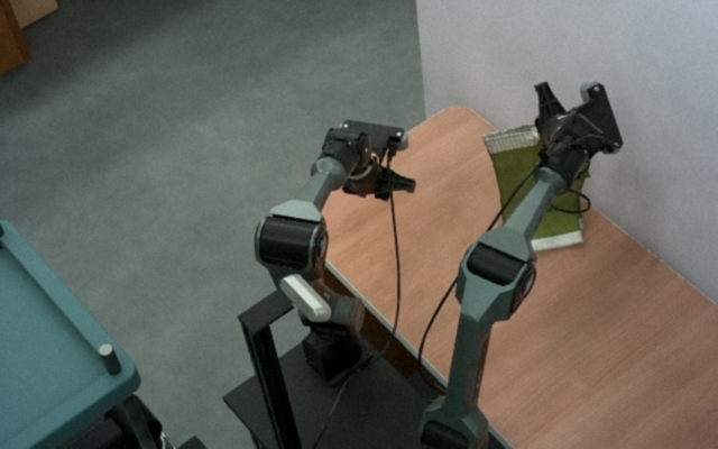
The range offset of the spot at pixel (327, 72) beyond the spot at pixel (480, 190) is 4.2 ft.
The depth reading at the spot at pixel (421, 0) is 8.4 ft.
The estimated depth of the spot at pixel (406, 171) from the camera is 8.3 ft.
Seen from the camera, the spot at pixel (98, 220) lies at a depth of 11.4 ft.
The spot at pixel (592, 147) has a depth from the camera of 6.4 ft.
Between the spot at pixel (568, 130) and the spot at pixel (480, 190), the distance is 1.8 ft.
